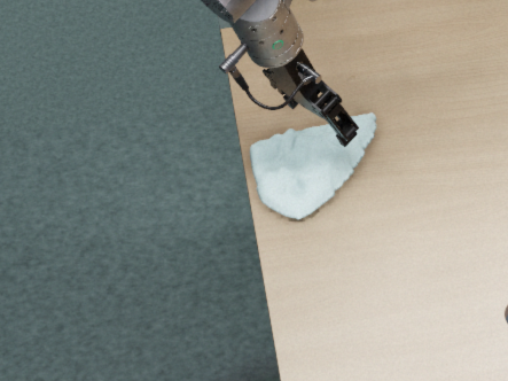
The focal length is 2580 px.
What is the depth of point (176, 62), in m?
3.652
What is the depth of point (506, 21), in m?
2.791
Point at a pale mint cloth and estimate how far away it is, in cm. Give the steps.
Location: (314, 162)
Edges: (255, 181), (361, 160)
Size in the image = sqrt((361 - 255)^2 + (181 - 160)^2) = 108 px
Actual size: about 11.1 cm
Distance from the camera = focal length * actual size / size in the image = 2580 * 11.1 / 108 = 265.2 cm
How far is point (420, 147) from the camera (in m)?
2.667
